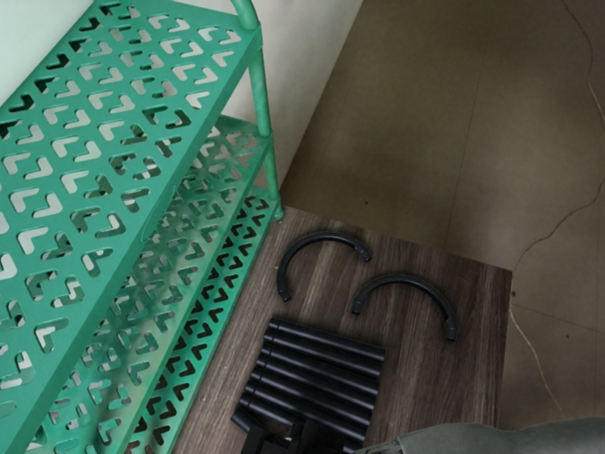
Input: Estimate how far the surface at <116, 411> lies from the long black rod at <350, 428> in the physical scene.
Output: Around 368 mm.
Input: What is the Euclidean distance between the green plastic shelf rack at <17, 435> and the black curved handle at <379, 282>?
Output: Around 604 mm.
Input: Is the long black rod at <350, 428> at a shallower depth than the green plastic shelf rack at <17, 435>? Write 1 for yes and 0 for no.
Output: 0
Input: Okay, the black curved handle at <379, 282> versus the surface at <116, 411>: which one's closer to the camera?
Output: The surface at <116, 411>.
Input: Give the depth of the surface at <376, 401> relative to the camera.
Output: Around 716 mm.
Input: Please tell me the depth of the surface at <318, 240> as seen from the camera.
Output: Around 849 mm.
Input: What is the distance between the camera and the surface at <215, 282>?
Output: Around 736 mm.
